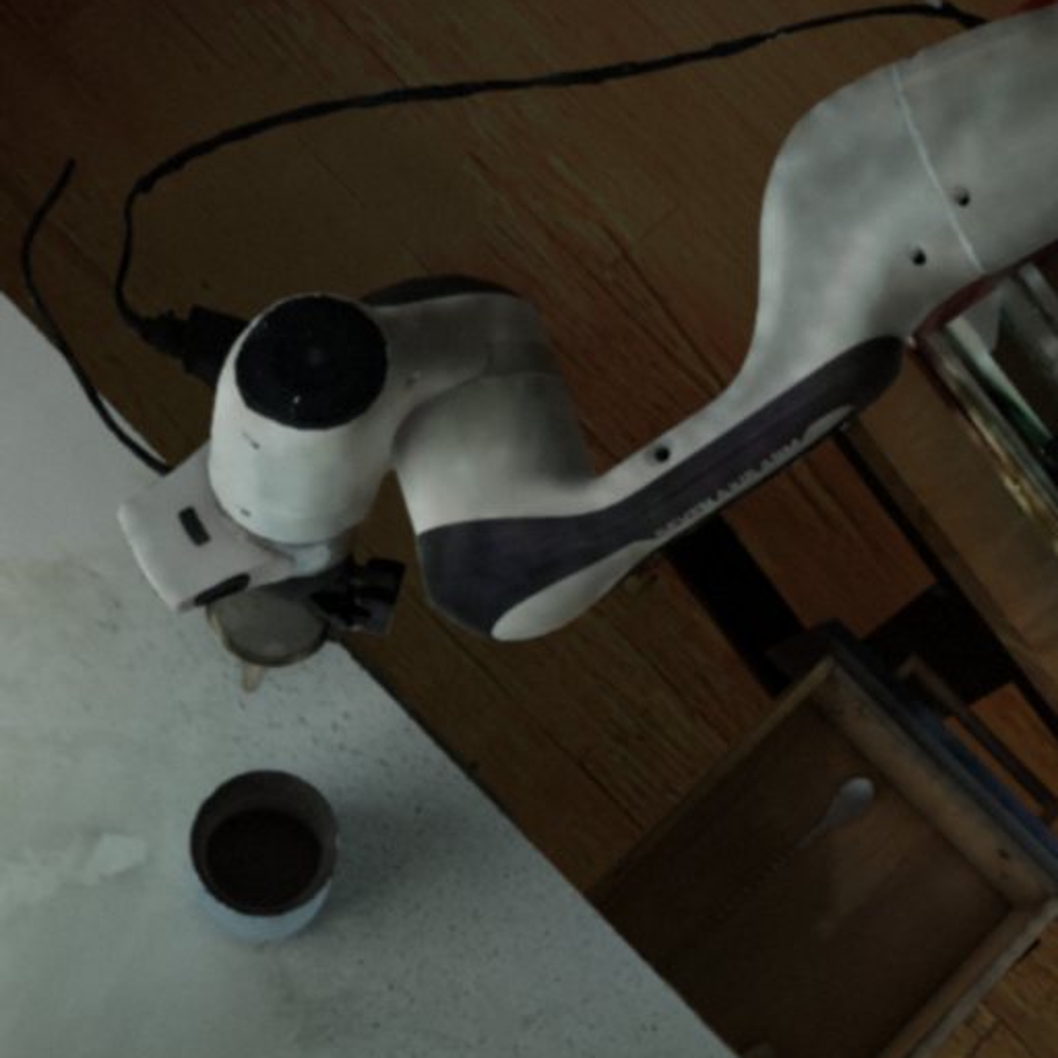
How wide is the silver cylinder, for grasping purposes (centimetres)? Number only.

8

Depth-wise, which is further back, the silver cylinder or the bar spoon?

bar spoon

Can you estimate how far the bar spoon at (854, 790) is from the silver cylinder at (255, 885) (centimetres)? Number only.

57

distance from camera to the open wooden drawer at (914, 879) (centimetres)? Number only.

171

